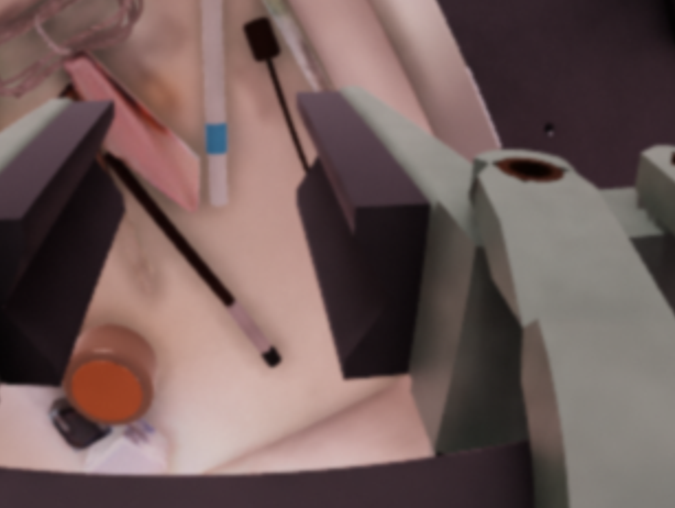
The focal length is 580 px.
(1) How far away does the spot at pixel column 623, row 126 sit from the point where this was shot?
(A) 54.2 cm
(B) 82.2 cm
Solution: A
(2) What's the straight distance from the spot at pixel column 537, row 36 over to the white marker at column 212, row 20?
(A) 13.4 cm
(B) 37.9 cm
(C) 63.7 cm
(D) 22.5 cm
Solution: B
(3) Distance of the round container at column 119, row 346 from the lens?
(A) 24.3 cm
(B) 34.1 cm
Solution: A
